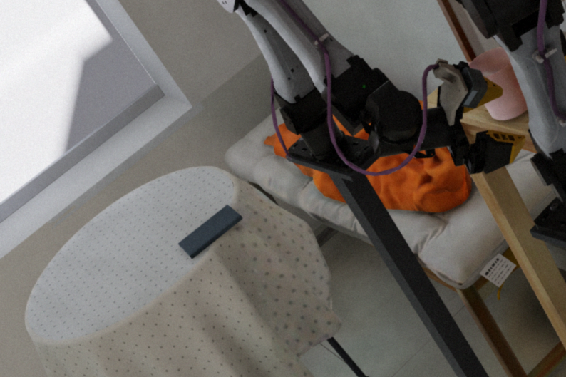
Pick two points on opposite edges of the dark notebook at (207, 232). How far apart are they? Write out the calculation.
True size ~ 15.0 cm
Endpoints: (184, 251), (235, 211)
Apparent size = sqrt((235 - 184)**2 + (251 - 211)**2) = 65 px
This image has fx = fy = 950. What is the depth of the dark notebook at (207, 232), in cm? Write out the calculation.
Distance = focal length * true size / apparent size = 950 * 15.0 / 65 = 219.2 cm
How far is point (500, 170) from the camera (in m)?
1.720
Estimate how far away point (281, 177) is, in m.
2.796
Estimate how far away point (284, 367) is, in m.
2.199
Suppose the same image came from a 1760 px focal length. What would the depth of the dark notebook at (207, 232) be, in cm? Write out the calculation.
Distance = focal length * true size / apparent size = 1760 * 15.0 / 65 = 406.2 cm
